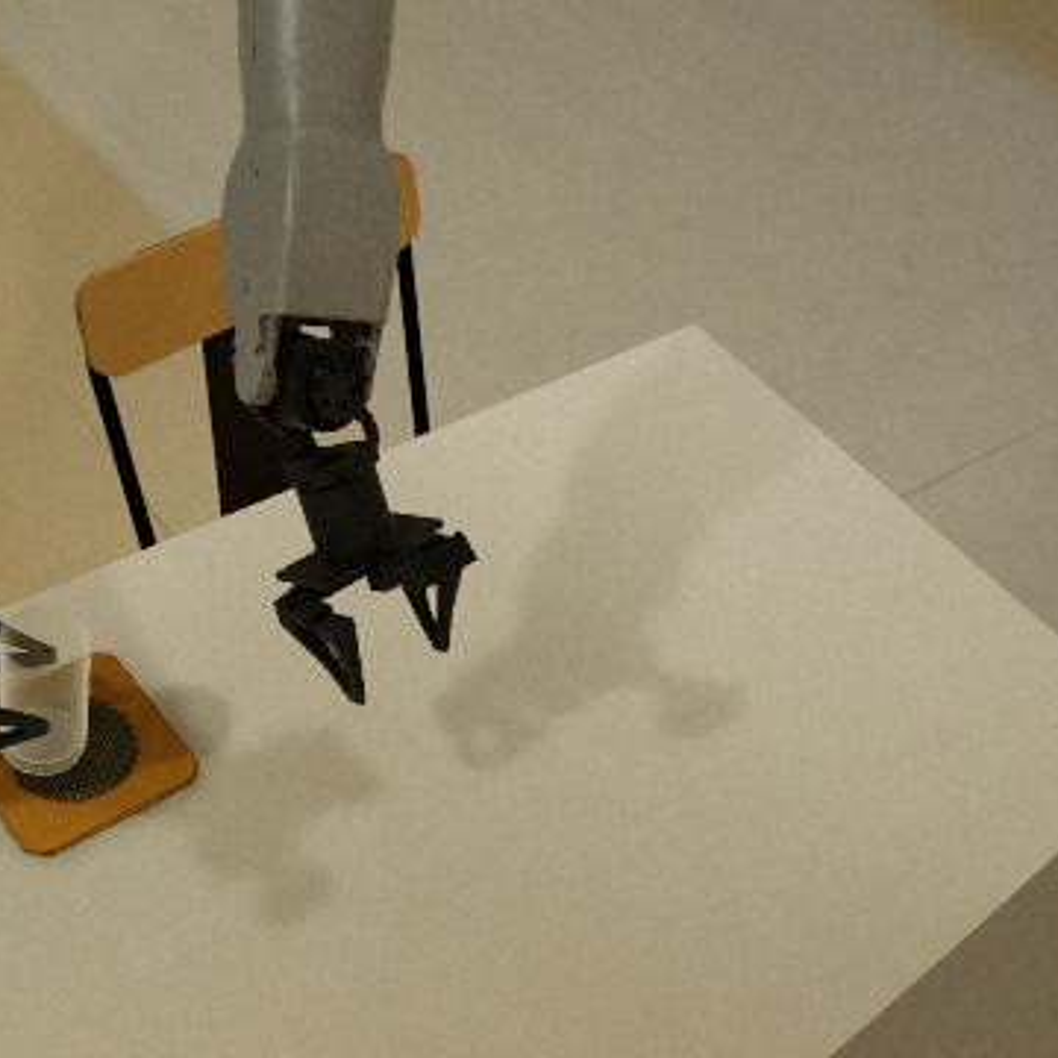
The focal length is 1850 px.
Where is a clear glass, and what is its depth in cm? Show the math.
Pixel: (33, 656)
Edge pixels: (44, 603), (44, 775)
Size in the image = 775 - 603 = 172 px
Actual size ≈ 12.8 cm
Distance from the camera = focal length × actual size / size in the image = 1850 × 12.8 / 172 = 137.7 cm
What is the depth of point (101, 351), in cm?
164.4
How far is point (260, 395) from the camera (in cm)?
120.3
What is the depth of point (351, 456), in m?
1.220
